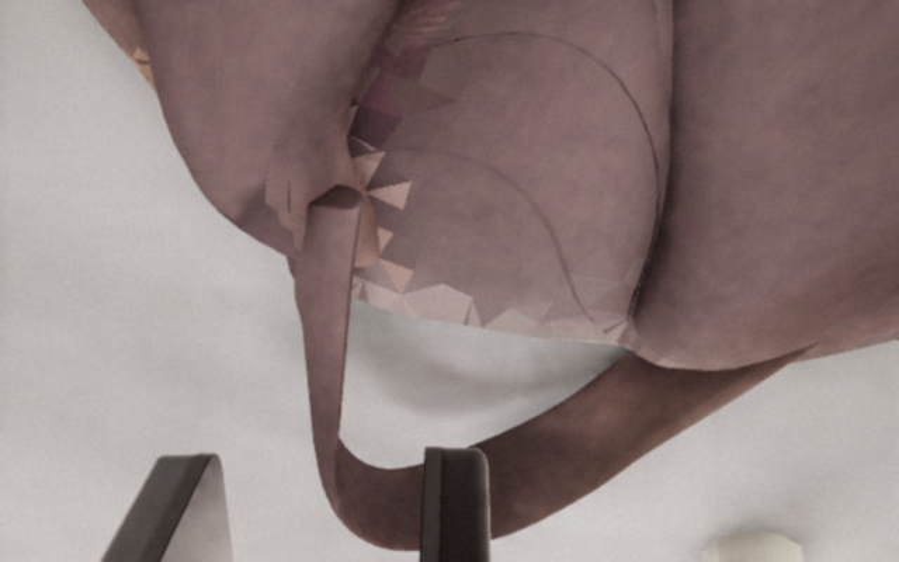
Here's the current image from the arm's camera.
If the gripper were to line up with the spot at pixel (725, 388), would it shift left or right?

Right

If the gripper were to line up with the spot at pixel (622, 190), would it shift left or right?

Right

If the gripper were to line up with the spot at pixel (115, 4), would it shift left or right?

Left

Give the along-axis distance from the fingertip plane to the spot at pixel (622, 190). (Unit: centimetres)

Roughly 1.4 centimetres

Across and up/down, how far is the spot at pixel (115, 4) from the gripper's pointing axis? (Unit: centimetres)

Left 2.2 centimetres / up 5.8 centimetres

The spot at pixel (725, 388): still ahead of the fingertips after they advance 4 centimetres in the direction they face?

No

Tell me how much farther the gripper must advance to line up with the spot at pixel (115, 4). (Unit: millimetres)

Roughly 12 millimetres

